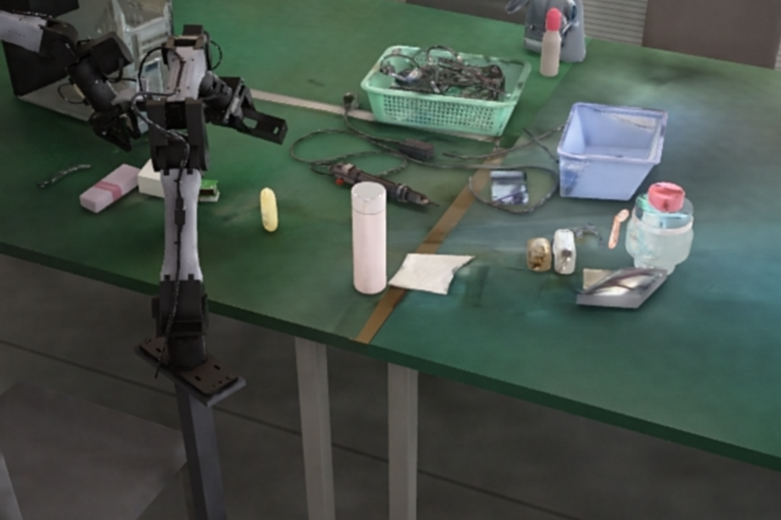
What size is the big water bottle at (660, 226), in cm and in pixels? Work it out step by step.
True size ≈ 17.0 cm
Edge pixels: (651, 268), (670, 184)
Apparent size = √((670 - 651)² + (268 - 184)²) = 86 px
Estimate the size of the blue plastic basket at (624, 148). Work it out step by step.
True size ≈ 22.8 cm
Edge pixels: (557, 148), (660, 156)
Apparent size = √((660 - 557)² + (156 - 148)²) = 103 px
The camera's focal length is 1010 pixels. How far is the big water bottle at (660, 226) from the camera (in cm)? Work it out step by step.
Depth = focal length · true size / apparent size = 1010 · 17.0 / 86 = 199.7 cm
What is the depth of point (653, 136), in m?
2.471
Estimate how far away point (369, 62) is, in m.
2.871
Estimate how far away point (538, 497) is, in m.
2.547
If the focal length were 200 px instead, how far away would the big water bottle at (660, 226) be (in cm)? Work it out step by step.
Depth = focal length · true size / apparent size = 200 · 17.0 / 86 = 39.5 cm
